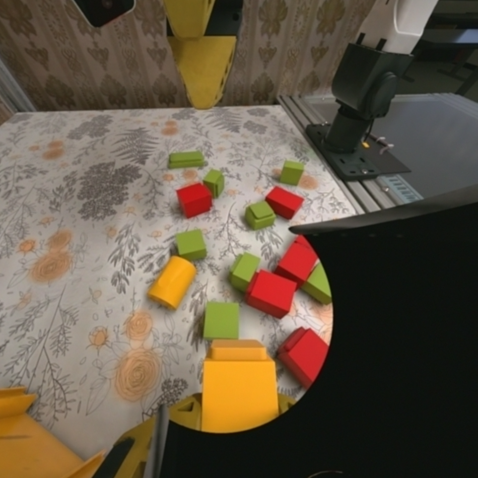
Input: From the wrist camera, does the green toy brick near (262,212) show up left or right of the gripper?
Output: Right for the green toy brick near (262,212).
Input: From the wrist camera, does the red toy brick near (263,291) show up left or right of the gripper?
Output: Right for the red toy brick near (263,291).
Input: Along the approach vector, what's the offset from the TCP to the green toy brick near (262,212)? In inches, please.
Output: Around 7.1 inches forward.
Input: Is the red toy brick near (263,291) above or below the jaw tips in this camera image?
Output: The red toy brick near (263,291) appears above the jaw tips in the camera image.
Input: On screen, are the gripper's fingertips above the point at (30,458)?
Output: Yes.
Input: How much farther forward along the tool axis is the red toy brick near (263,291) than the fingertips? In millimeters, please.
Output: 95 millimeters.
